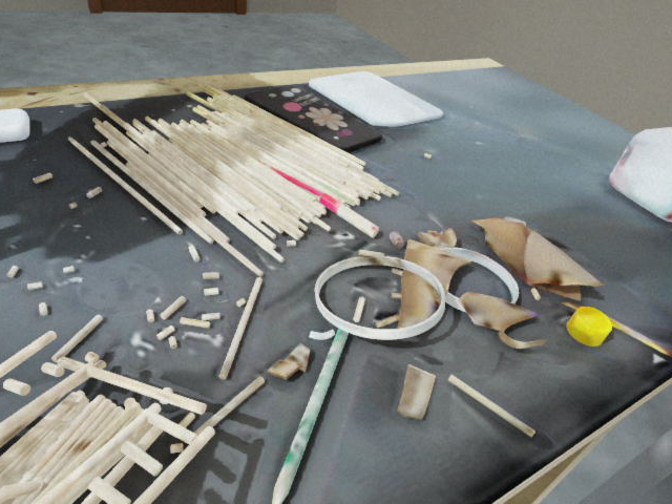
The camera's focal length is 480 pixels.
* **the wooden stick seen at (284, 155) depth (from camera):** 498 millimeters
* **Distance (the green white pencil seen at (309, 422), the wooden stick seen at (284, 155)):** 301 millimeters
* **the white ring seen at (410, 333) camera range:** 320 millimeters
